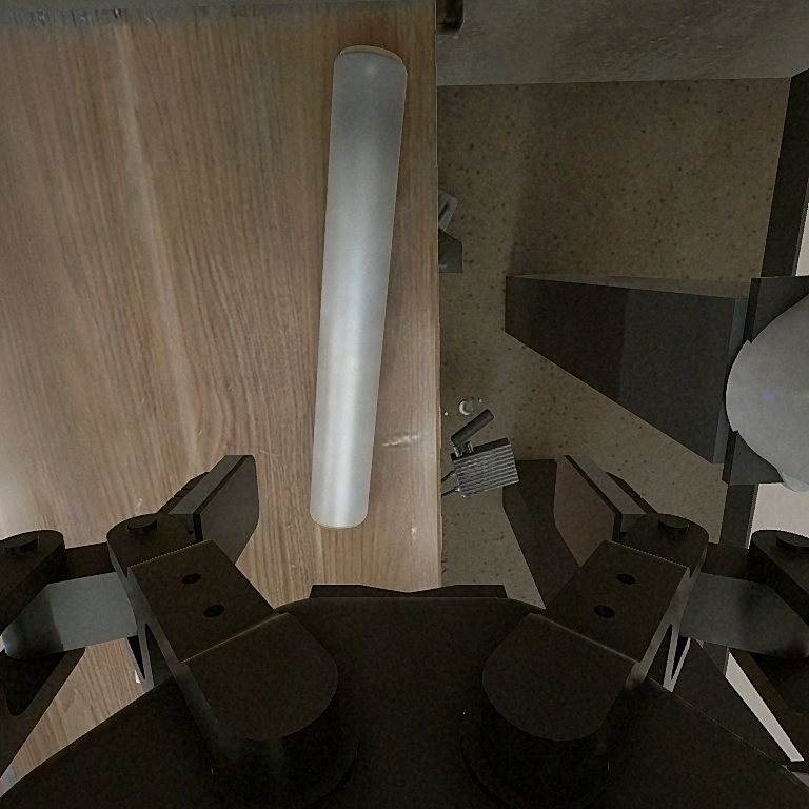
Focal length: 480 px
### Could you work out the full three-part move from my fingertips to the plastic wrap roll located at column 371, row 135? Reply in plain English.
Travel 2.1 cm to the left, 14.1 cm up and 20.0 cm forward.

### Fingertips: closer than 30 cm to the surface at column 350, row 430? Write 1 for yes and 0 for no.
1

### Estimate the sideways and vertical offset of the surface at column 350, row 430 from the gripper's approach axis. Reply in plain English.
To center the surface at column 350, row 430 on the tool axis, the gripper moves 4.0 cm to the left and 5.2 cm down.

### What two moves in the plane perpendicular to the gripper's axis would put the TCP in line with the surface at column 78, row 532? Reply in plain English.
In gripper coordinates, pointing the fingers straight at the surface at column 78, row 532 calls for a shift of 28.9 cm to the left and 16.3 cm down.

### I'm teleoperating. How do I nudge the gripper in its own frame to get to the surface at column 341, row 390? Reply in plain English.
In the end effector's own frame, reaching the surface at column 341, row 390 takes a move of 4.5 cm to the left, 2.2 cm down and 20.2 cm forward.

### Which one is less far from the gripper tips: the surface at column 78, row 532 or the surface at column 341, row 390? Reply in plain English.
Closer one's the surface at column 341, row 390.

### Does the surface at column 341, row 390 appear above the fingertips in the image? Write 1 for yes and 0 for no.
1.

